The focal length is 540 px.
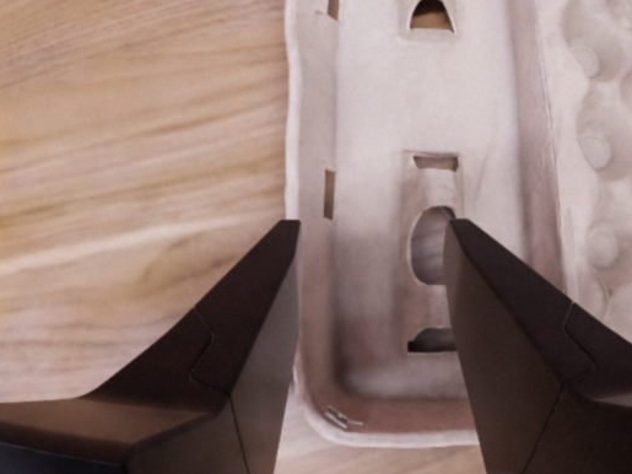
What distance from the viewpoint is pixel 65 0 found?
25.8 cm

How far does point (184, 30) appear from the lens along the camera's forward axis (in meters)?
0.252

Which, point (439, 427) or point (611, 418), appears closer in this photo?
point (611, 418)

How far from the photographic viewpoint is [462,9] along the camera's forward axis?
0.799 feet

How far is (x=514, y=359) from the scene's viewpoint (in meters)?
0.071

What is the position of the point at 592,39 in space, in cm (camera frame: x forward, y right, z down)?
(23.5, 14.0, -9.7)

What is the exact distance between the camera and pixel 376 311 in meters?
0.228

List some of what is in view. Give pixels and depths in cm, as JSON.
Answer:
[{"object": "beige egg carton", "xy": [597, 48], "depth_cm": 23.6}]

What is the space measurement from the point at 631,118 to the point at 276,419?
217mm

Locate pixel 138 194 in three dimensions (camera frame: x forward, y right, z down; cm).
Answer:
(24.2, -8.3, -1.8)

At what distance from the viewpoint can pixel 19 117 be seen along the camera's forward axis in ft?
0.819

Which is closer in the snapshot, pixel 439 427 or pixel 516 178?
pixel 439 427

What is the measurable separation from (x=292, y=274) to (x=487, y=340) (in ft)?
0.109

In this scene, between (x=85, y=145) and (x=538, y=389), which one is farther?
(x=85, y=145)

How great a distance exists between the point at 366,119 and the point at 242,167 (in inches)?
2.37

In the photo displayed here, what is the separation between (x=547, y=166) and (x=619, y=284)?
2.51 inches

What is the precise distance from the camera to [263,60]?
0.812ft

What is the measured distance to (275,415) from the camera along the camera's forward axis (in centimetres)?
8.4
